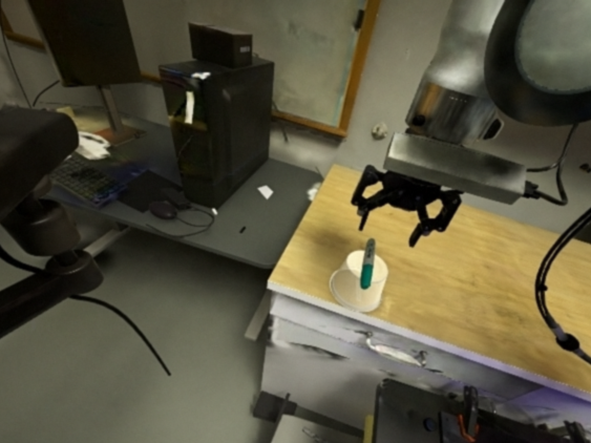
What is the distance between the camera and the plastic cup located at (353, 291)?

46 centimeters

Check whether the width of the dark box located at (224, 47) is under 20 centimeters. True or false?

true

Determine the distance from the plastic cup located at (353, 291) to the keyboard located at (90, 193).

94 centimeters

If I drew a straight line from the dark box located at (224, 47) to the computer located at (230, 104), how long would it be?

16 centimeters

